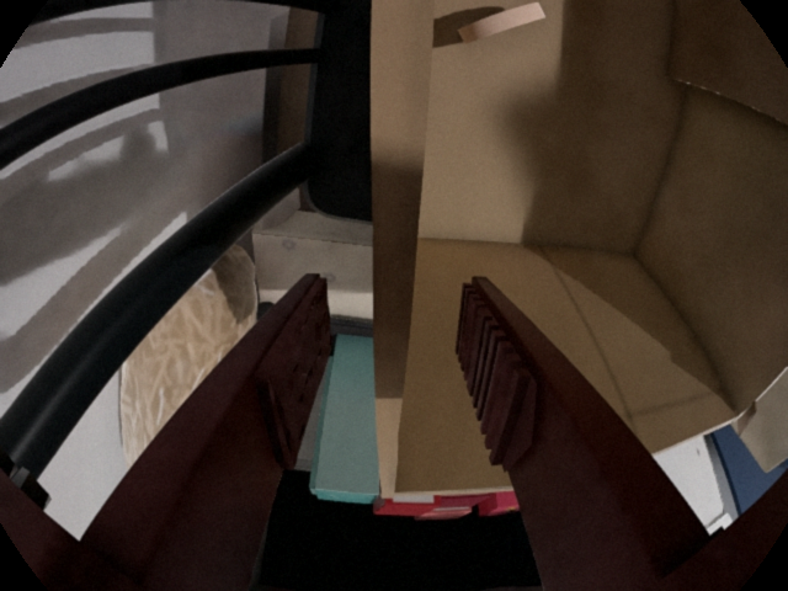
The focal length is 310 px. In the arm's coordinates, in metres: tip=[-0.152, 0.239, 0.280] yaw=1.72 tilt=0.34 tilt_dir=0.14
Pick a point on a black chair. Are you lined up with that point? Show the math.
Black chair: pixel (342, 48)
Spot straight below the gripper: (395, 138)
Error right in the picture ≈ -0.044 m
Error up in the picture ≈ 0.079 m
Picture right, in the arm's axes = (cos(yaw), sin(yaw)) = (cos(1.72), sin(1.72)) = (-0.149, 0.989)
Picture up, in the arm's axes = (-sin(yaw), cos(yaw)) = (-0.989, -0.149)
Move = error right × picture right + error up × picture up = -0.044 × (-0.149, 0.989) + 0.079 × (-0.989, -0.149) = (-0.072, -0.055) m
Target = tip + move = (-0.152, 0.239) + (-0.072, -0.055) = (-0.224, 0.184) m
Distance to move = √((-0.072)² + (-0.055)²) = 0.091 m
Lined up (within 0.02 m)? 0.091 ≥ 0.02, so no
